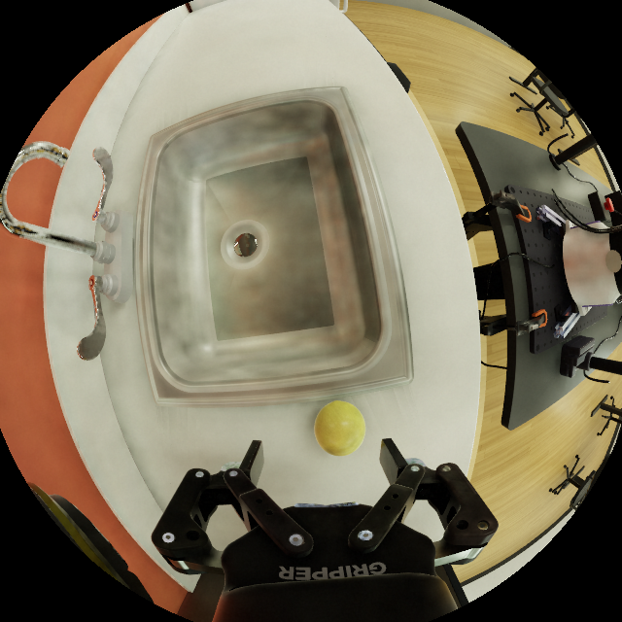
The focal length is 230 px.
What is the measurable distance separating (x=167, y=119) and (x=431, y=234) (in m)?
0.507

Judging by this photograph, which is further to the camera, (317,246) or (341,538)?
(317,246)

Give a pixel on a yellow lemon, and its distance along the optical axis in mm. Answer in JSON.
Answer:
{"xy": [344, 431], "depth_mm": 207}

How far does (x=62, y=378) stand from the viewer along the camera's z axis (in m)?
0.183

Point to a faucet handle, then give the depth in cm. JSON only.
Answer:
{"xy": [107, 164], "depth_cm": 19.3}

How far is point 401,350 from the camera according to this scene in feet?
0.840

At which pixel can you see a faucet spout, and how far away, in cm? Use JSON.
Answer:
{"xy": [88, 250], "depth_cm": 19.8}

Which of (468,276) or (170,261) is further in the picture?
(170,261)

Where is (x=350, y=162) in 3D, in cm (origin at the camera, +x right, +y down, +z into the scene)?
(5.2, -19.7, 25.7)

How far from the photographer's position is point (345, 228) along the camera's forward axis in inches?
13.51

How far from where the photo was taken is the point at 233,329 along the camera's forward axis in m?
0.376

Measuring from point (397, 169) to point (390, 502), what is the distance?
343mm

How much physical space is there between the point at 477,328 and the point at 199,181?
54.7 cm

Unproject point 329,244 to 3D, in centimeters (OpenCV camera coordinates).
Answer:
(3.1, -11.0, 36.6)

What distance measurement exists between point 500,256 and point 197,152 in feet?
1.905

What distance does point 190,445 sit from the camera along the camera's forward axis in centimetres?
27.1

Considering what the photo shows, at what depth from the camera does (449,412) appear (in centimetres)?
25.8

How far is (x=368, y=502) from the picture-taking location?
0.865 ft

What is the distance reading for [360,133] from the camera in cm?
25.2

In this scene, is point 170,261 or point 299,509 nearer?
point 299,509
